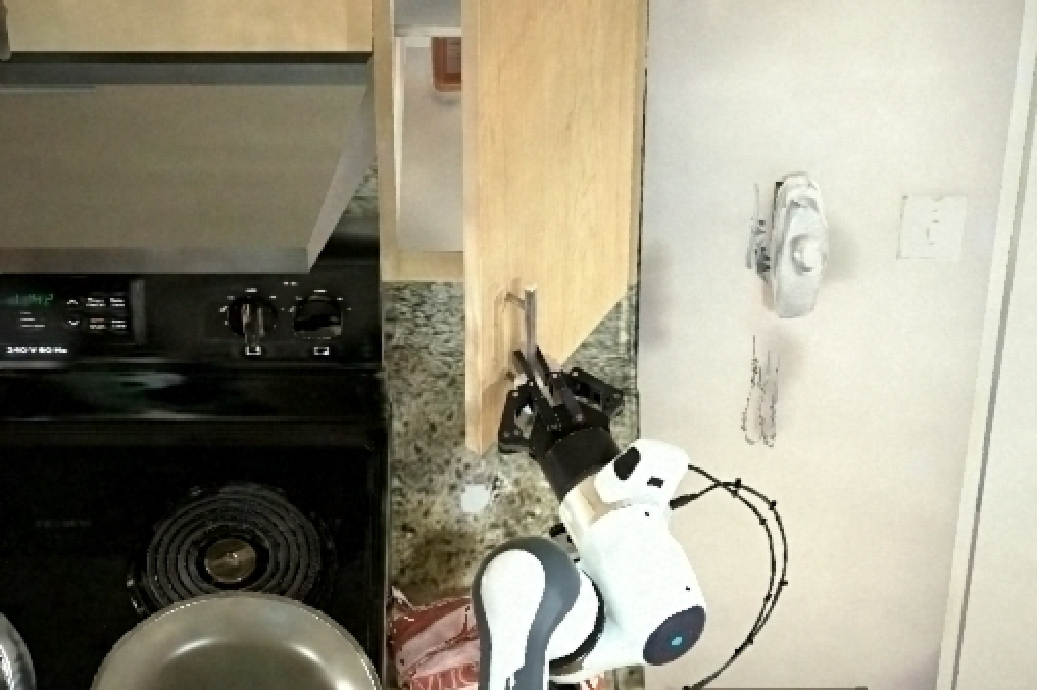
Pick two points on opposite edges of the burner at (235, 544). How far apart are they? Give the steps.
Real span ≈ 18.2 cm
Edges: (149, 547), (315, 542)
Span in the image = √((315 − 149)² + (547 − 542)²) = 166 px
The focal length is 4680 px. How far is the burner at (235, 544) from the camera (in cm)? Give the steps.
Distance from the camera = focal length × real span ÷ span in the image = 4680 × 18.2 ÷ 166 = 513.1 cm
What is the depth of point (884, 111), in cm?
496.8
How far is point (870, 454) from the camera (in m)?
5.476
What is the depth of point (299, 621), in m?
5.033
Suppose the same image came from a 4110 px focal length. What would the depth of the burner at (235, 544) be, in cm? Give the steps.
Distance from the camera = focal length × real span ÷ span in the image = 4110 × 18.2 ÷ 166 = 450.6 cm
